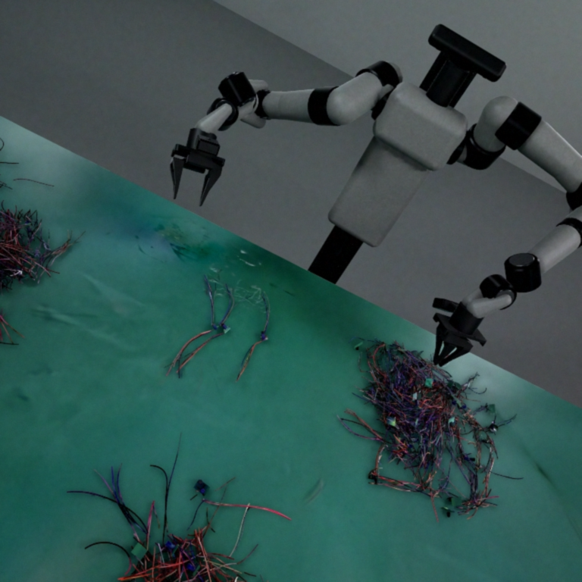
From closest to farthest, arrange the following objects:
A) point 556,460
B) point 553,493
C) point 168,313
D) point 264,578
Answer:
point 264,578 → point 168,313 → point 553,493 → point 556,460

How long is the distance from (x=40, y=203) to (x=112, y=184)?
18.9cm

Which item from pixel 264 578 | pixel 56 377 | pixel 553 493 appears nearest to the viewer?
pixel 264 578

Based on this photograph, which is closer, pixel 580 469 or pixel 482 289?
pixel 482 289

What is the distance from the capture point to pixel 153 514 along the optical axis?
2.614 feet

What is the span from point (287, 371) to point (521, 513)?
0.56 m

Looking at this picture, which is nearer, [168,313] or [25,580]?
[25,580]

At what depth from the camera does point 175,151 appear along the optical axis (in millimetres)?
1068

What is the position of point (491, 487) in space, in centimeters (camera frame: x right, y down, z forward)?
(41.7, 40.9, 111.4)

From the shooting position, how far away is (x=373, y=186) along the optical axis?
4.540ft

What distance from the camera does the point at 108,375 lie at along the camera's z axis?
925 mm

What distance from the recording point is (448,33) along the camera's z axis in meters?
1.16

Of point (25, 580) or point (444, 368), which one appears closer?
point (25, 580)

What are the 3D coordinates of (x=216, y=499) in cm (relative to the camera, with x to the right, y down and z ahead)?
(-11.9, 33.2, 85.3)

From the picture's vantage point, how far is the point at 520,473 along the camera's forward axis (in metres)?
1.18

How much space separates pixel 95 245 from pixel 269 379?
460 mm

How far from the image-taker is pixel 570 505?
3.855 feet

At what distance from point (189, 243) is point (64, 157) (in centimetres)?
36.9

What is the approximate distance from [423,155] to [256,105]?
42.4 cm

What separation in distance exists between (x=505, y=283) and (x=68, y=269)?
85.9 centimetres

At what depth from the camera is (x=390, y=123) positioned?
4.110 feet

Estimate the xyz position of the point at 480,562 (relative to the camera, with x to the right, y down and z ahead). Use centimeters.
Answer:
(34.7, 49.6, 97.7)

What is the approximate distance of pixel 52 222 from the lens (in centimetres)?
111.6
